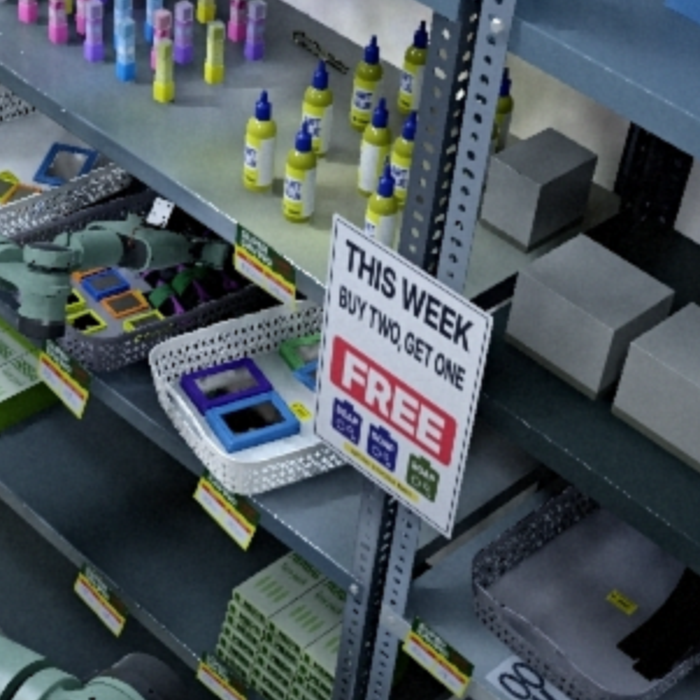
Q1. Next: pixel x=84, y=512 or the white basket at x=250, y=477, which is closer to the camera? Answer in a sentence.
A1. The white basket at x=250, y=477 is nearer.

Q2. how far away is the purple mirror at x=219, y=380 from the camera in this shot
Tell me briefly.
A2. About 2.06 m.

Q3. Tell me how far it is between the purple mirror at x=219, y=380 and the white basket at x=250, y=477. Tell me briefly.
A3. Somewhere around 0.21 m.

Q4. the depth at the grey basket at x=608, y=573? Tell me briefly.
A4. 1.88 m or so.

